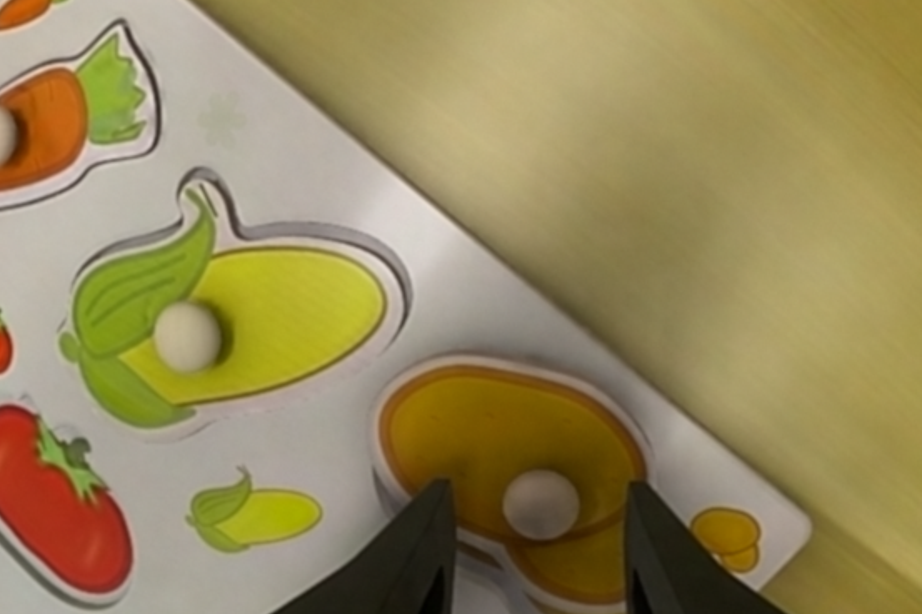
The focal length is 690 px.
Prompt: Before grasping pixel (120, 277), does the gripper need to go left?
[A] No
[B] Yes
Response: B

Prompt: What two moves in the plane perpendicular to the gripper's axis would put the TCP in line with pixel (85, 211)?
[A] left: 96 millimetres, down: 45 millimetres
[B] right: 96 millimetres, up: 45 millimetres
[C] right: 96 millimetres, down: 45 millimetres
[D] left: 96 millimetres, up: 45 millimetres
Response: D

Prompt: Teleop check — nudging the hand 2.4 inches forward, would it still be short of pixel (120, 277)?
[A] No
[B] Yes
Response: A

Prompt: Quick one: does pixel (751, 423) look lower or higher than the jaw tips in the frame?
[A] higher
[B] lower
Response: A

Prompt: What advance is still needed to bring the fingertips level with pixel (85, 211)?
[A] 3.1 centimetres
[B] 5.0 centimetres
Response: A

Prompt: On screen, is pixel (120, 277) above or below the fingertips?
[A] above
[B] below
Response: A

